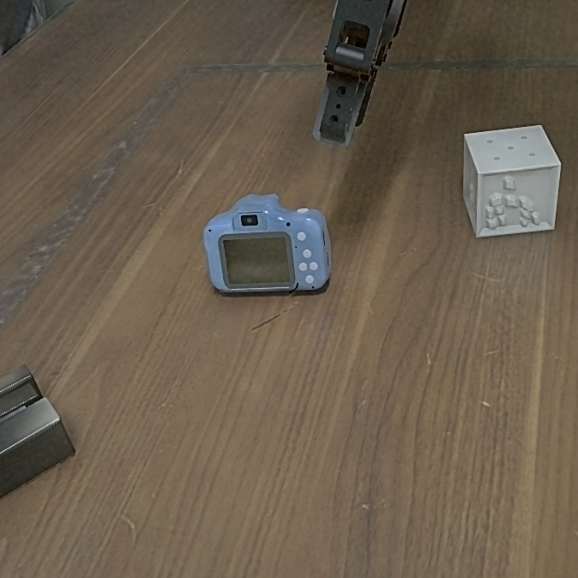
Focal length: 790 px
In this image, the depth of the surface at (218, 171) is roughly 26 inches.
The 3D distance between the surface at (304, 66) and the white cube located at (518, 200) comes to 14 inches.
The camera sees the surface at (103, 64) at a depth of 35 inches.
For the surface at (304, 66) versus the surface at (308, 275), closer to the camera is the surface at (308, 275).
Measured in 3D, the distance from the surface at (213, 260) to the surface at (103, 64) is 18 inches.
